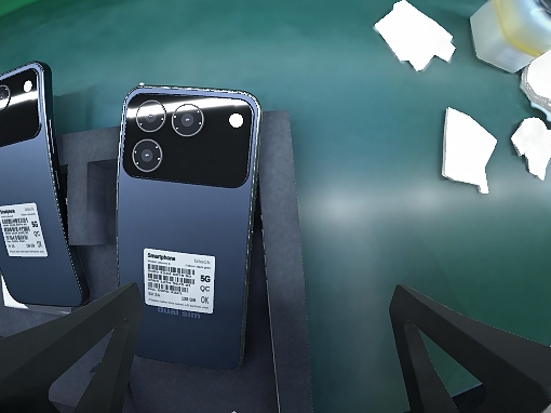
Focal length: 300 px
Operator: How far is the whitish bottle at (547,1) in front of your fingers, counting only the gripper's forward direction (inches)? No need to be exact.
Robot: 3 in more.
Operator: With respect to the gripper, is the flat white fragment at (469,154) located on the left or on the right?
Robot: That's right.
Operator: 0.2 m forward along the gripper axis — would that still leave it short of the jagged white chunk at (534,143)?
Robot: no
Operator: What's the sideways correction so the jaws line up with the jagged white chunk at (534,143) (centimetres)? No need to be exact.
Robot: Best guess: 24 cm right.
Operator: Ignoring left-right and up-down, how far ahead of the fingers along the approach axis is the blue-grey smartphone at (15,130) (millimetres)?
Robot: 63 mm more.
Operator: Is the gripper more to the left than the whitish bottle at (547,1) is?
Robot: yes
